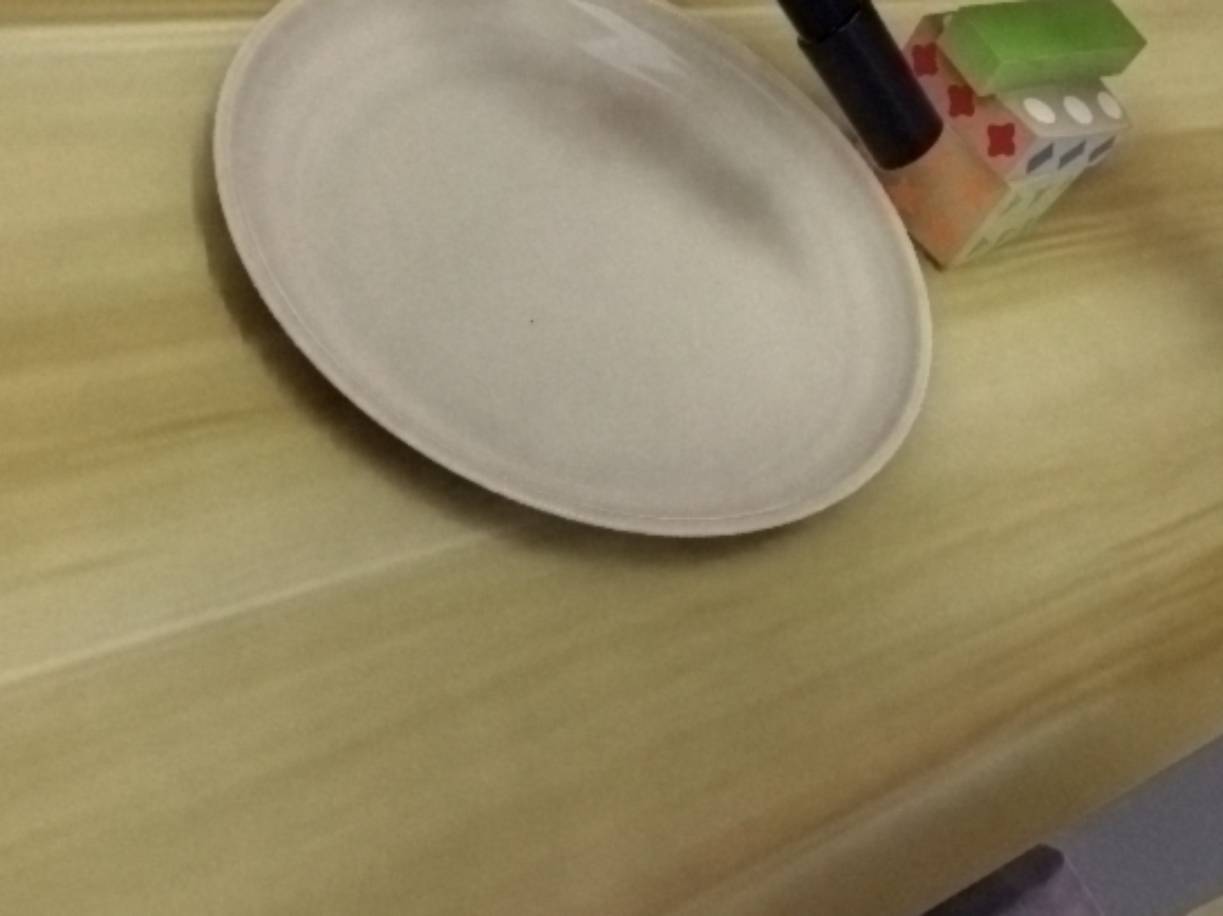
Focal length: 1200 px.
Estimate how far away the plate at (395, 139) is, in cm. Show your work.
Real size ≈ 19.5 cm
Edge pixels: (228, 71), (915, 414)
Size in the image = √((915 − 228)² + (414 − 71)²) = 768 px
Depth = focal length × real size / size in the image = 1200 × 19.5 / 768 = 30.5 cm
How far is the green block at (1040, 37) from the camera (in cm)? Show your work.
Real size ≈ 2.5 cm
Edge pixels: (1035, 0), (1048, 85)
Size in the image = √((1048 − 1035)² + (85 − 0)²) = 86 px
Depth = focal length × real size / size in the image = 1200 × 2.5 / 86 = 34.9 cm
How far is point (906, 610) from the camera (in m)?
0.314
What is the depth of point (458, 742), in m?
0.250
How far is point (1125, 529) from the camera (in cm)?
36.3
